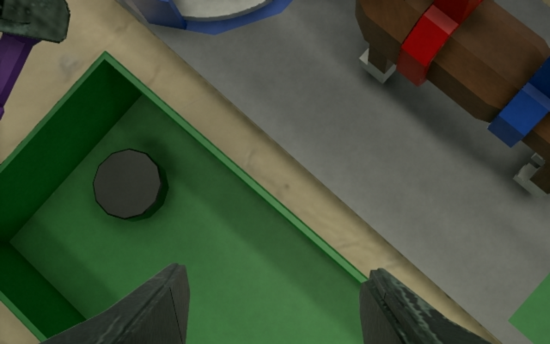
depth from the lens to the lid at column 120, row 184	37.7 cm
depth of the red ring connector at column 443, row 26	27.8 cm
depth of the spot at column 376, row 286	12.9 cm
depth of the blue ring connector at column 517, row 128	28.0 cm
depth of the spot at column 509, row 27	28.1 cm
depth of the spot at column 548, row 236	36.6 cm
